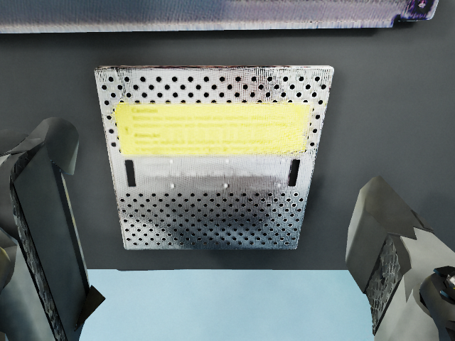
Q: For my lab report, what is the width of the perforated metal shield?
(A) 15.8 cm (B) 3.8 cm (C) 32.1 cm (D) 7.8 cm
A: D
